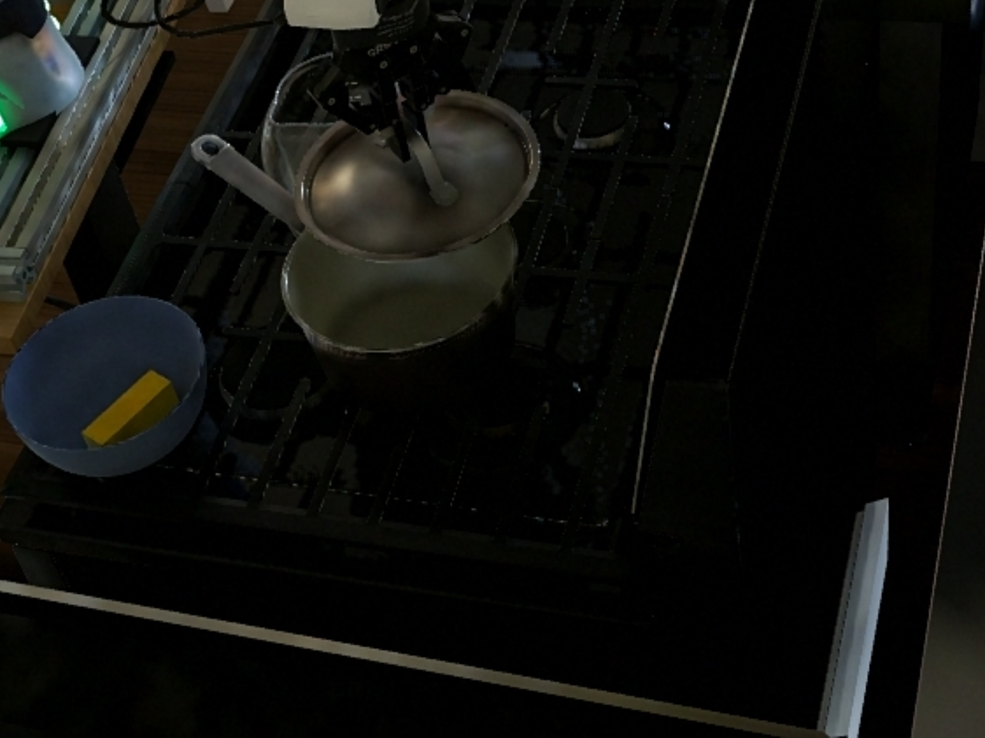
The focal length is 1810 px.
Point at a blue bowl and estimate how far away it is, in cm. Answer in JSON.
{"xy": [79, 369], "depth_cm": 154.7}
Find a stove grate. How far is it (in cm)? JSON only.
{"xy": [30, 468], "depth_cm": 150.1}
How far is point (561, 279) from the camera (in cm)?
154.1
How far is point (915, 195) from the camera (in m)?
1.964
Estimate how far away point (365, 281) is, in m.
1.554
